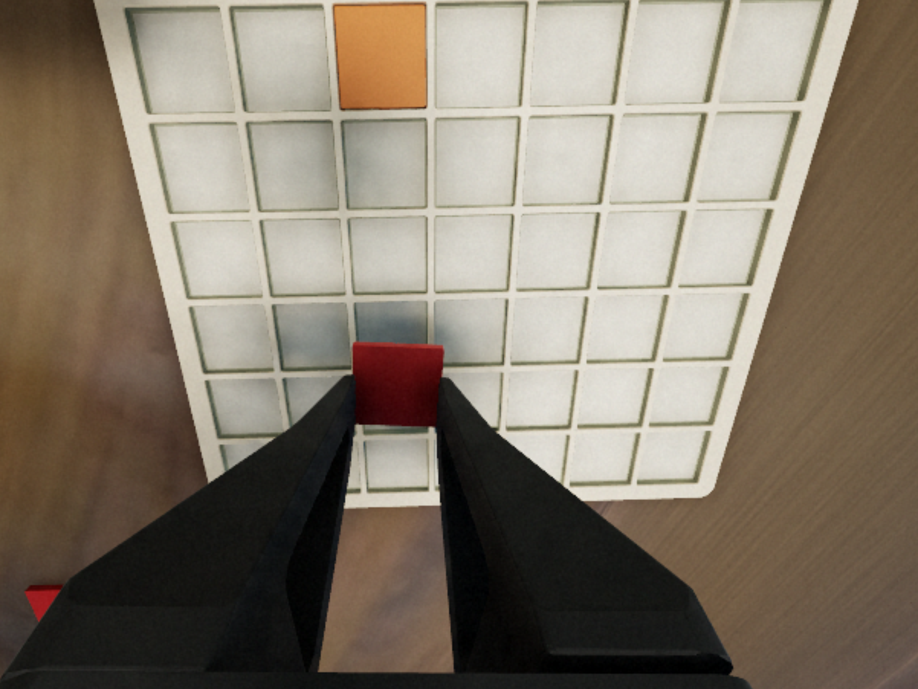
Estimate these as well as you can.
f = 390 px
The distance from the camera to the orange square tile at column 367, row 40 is 11.4 cm.
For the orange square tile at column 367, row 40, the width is 2.6 cm.
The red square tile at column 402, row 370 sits 11.2 cm from the camera.
